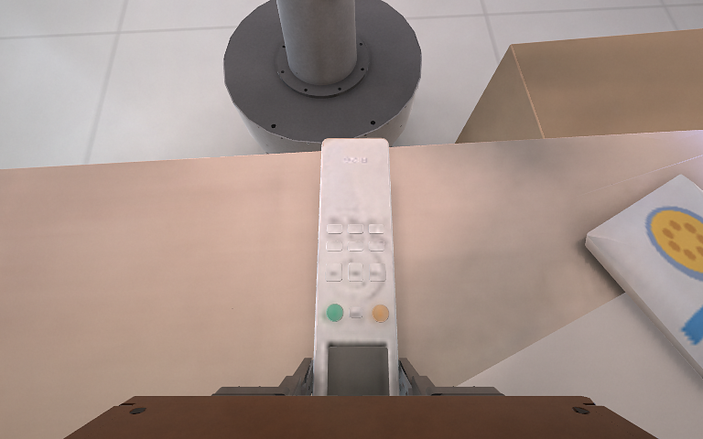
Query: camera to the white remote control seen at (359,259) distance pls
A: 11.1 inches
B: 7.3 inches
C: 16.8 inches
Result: B: 7.3 inches
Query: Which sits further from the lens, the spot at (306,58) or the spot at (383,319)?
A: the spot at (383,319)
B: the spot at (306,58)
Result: B: the spot at (306,58)
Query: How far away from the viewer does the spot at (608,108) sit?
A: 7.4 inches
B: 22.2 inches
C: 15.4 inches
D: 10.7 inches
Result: B: 22.2 inches
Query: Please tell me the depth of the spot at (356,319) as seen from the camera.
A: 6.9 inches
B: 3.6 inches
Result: A: 6.9 inches
